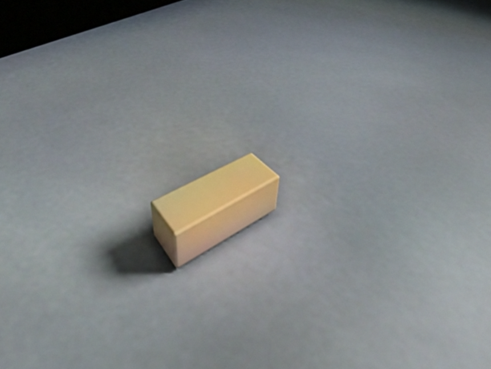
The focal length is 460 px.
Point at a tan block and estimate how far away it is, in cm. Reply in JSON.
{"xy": [181, 236], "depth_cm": 18.6}
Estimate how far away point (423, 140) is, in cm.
27.1
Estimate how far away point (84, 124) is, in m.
0.288
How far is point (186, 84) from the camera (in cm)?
32.6
